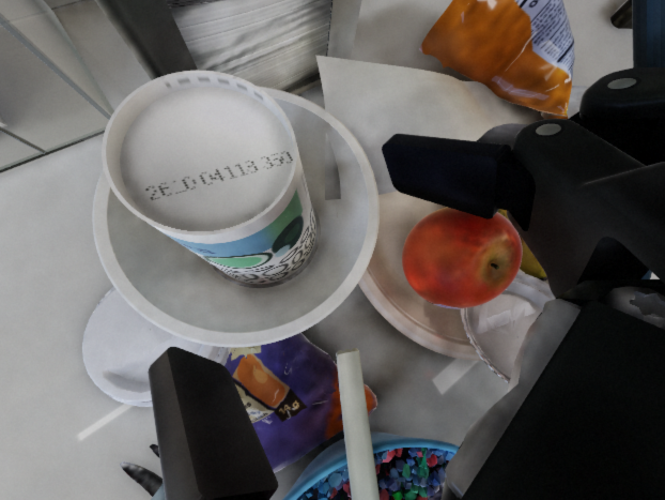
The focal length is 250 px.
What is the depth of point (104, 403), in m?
0.158
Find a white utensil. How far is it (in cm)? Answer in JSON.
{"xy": [351, 381], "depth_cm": 10.9}
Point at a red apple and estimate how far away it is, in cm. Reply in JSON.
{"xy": [454, 263], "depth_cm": 14.1}
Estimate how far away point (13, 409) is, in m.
0.150
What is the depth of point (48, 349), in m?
0.159
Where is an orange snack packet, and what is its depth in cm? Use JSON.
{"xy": [501, 50], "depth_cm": 19.7}
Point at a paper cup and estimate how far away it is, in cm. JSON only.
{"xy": [251, 181], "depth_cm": 8.9}
